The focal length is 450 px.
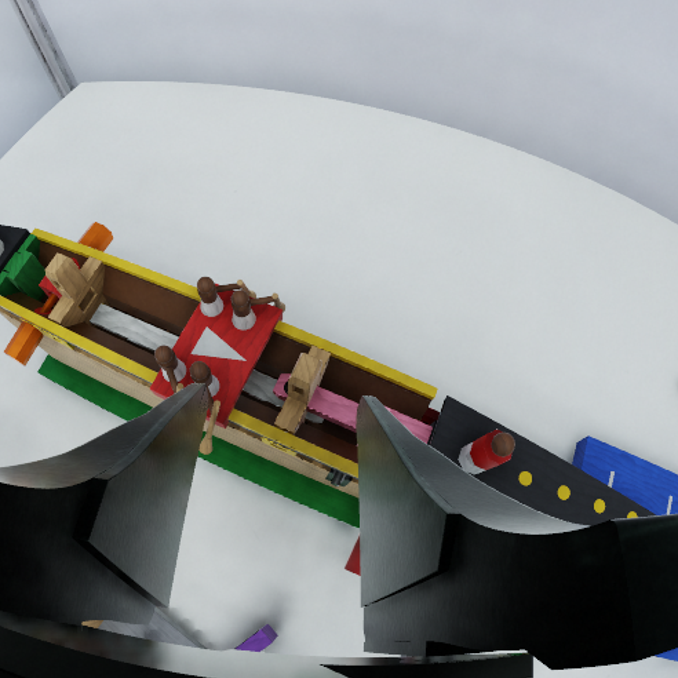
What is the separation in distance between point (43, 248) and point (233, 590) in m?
0.248

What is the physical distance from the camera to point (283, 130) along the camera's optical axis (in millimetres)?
432

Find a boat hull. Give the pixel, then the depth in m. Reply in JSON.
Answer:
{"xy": [144, 365], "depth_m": 0.210}

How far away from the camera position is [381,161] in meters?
0.404

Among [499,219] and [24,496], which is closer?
[24,496]

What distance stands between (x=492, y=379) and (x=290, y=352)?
0.153 metres

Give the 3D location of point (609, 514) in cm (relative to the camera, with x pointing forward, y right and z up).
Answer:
(18.1, 13.7, -8.1)

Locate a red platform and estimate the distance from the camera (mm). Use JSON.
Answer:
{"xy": [243, 320], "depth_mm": 205}

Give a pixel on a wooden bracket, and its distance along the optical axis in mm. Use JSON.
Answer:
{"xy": [73, 290], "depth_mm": 209}

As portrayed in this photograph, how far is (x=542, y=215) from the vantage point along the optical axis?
373 mm

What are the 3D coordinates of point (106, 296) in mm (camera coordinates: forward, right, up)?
(240, -137, 28)

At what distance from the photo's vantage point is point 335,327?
319 millimetres

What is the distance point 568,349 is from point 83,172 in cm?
51.1

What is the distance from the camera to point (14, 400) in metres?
0.293

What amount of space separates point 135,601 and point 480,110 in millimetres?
489

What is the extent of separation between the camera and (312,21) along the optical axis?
391 mm

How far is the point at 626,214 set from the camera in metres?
0.381

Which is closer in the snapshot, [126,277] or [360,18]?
[126,277]

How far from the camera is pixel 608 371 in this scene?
30.1 centimetres
